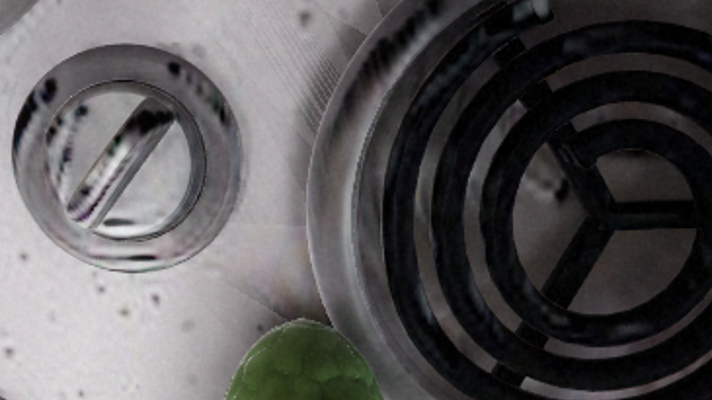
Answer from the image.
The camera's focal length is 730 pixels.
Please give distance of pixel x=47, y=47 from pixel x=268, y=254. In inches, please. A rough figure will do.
3 in

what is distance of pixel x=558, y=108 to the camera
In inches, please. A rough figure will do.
6 in

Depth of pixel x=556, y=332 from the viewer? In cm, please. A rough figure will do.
16 cm

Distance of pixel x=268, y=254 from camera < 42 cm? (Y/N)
Y

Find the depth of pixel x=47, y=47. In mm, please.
165 mm

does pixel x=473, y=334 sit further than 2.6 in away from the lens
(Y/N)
Y

